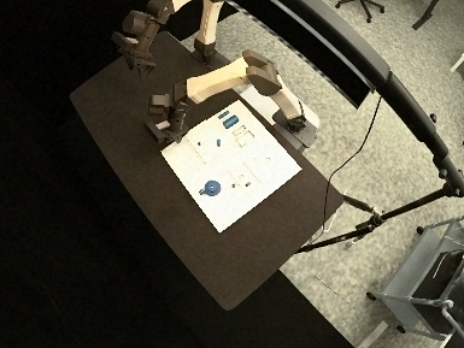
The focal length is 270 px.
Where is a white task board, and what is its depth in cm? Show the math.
Position in the image: (209, 160)
Opposite edges: (190, 192), (269, 132)
Size in the image = √((269 - 190)² + (192 - 132)²) = 99 px
Actual size ≈ 38.3 cm
Depth = focal length × actual size / size in the image = 270 × 38.3 / 99 = 104.5 cm
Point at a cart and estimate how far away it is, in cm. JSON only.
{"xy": [459, 278], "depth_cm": 85.0}
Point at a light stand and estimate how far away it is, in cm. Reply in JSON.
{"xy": [285, 18], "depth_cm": 34.4}
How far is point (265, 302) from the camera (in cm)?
149.2
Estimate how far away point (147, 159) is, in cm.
102.1
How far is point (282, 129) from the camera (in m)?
1.074
